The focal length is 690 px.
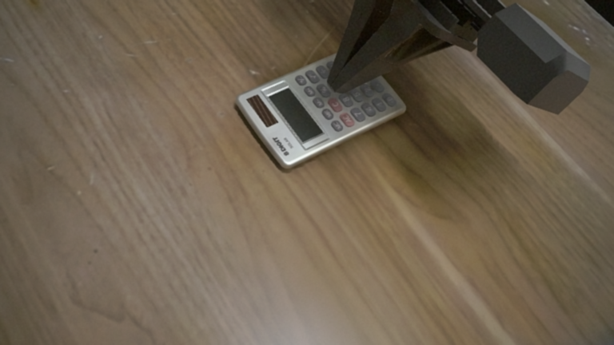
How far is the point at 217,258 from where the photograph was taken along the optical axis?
349 mm

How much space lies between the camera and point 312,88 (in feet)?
1.329

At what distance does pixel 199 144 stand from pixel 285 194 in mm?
57

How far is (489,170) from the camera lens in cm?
39.6

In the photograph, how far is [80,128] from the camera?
38.3cm

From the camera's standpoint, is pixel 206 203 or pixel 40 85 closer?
pixel 206 203

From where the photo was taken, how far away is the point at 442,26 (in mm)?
337

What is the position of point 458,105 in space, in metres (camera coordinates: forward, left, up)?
(0.420, -0.092, 0.041)

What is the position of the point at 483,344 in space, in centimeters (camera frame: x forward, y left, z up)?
(33.8, -8.7, -8.5)

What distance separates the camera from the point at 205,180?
1.223ft

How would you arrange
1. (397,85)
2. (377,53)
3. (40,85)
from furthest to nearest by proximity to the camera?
1. (397,85)
2. (40,85)
3. (377,53)

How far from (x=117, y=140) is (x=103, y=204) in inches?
1.59

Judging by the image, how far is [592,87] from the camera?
1.444ft

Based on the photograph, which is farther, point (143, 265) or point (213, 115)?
point (213, 115)

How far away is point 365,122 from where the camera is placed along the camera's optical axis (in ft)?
1.301

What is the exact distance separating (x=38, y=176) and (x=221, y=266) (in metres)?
0.110

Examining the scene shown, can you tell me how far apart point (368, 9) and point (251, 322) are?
0.173 meters

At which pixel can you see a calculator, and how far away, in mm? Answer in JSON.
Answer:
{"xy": [287, 120], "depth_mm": 392}
